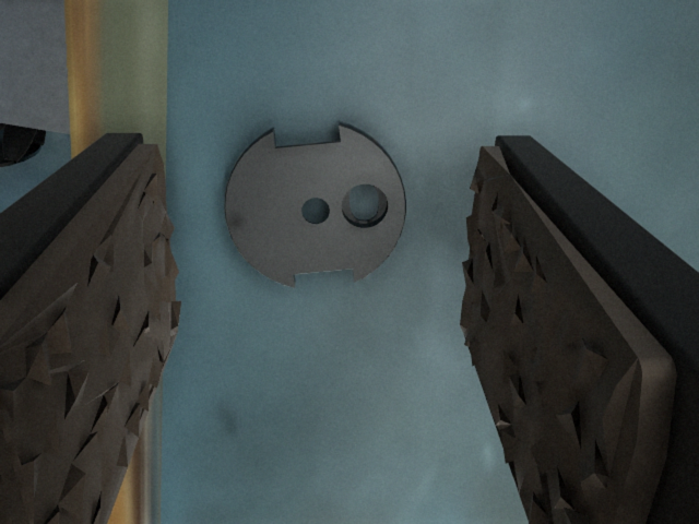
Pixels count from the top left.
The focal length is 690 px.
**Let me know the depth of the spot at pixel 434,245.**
approx. 0.098m

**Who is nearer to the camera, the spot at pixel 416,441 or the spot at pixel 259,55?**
the spot at pixel 259,55

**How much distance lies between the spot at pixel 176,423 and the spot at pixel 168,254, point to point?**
approx. 0.041m

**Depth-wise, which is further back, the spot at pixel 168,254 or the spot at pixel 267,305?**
the spot at pixel 267,305

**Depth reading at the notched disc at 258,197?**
approx. 0.091m

